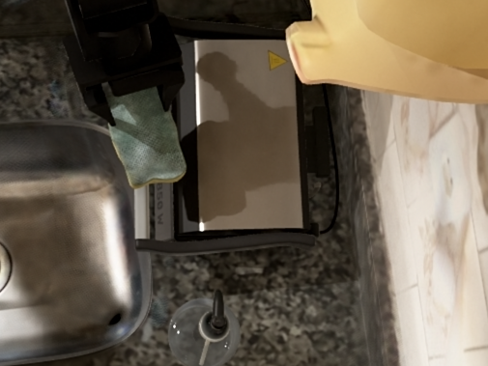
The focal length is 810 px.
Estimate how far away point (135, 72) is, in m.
0.75
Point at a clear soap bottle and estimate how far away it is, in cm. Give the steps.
Position in the image: (201, 320)
Edge pixels: (171, 350), (236, 317)
Size in pixels = √((236 - 171)² + (350 - 317)²) = 73 px
True size ≈ 7.4 cm
Depth = focal length × true size / size in pixels = 810 × 7.4 / 73 = 82.1 cm
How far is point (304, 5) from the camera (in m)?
1.03
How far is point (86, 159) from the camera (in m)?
1.10
